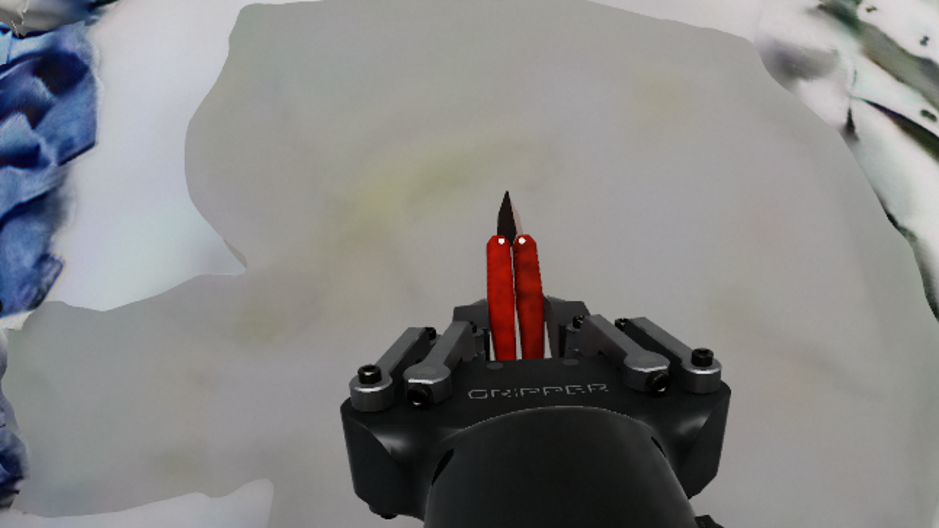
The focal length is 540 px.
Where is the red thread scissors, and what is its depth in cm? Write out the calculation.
Location: (505, 277)
Opposite edges: (487, 277), (540, 273)
Apparent size = sqrt((540 - 487)^2 + (277 - 273)^2) = 53 px
Actual size: about 2.3 cm
Depth = focal length * actual size / apparent size = 540 * 2.3 / 53 = 23.4 cm
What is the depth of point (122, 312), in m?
0.339
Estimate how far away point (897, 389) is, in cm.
26.7
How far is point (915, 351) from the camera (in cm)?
26.8
